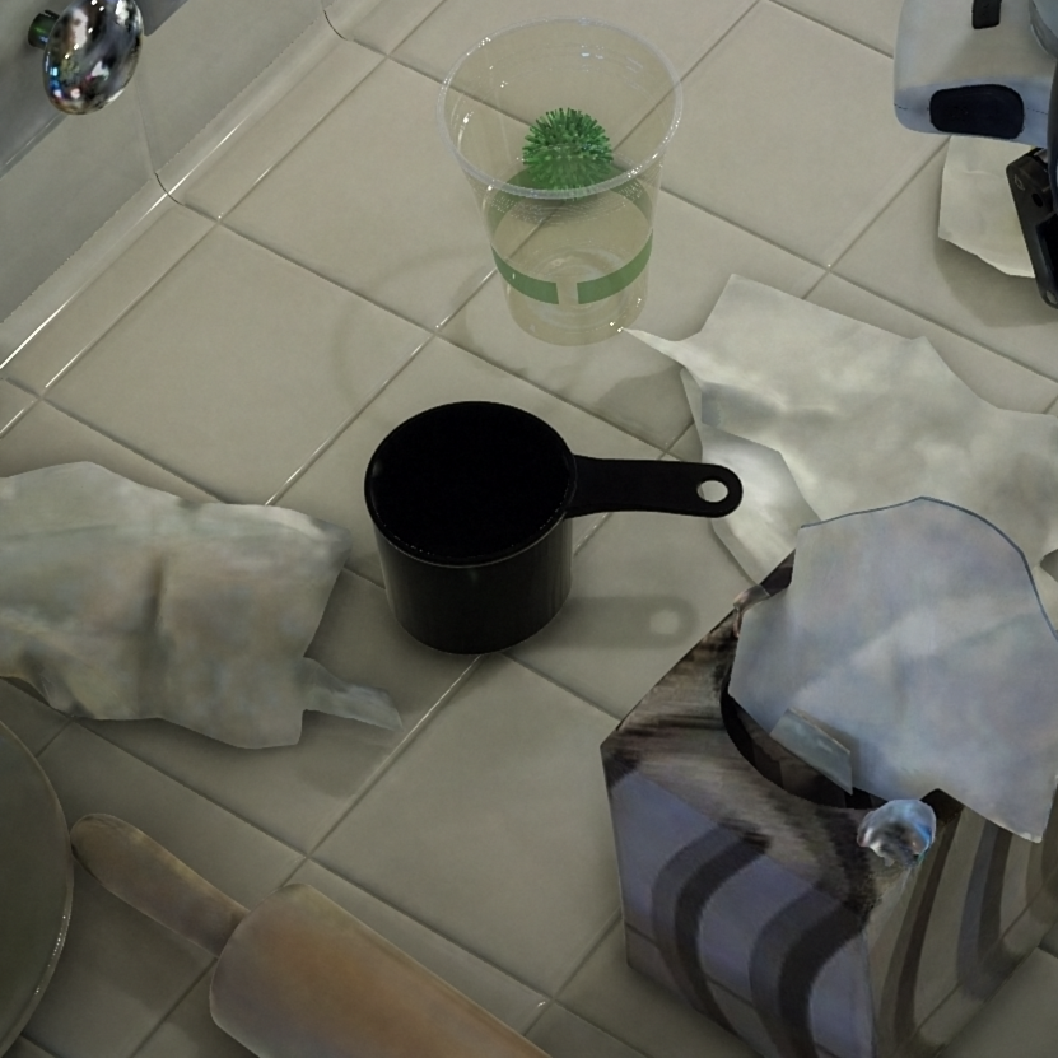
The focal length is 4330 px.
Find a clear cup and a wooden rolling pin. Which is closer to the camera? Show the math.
Clear cup: pixel (569, 266), depth ≈ 165.1 cm
Wooden rolling pin: pixel (388, 1001), depth ≈ 144.1 cm
Compare the depths: 144.1 < 165.1
Closer: wooden rolling pin
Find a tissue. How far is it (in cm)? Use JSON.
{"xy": [882, 657], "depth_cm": 137.9}
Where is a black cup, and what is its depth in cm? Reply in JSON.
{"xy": [489, 476], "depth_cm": 163.0}
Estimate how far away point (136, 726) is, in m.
1.592
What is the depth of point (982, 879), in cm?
142.9
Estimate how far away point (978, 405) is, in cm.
165.6
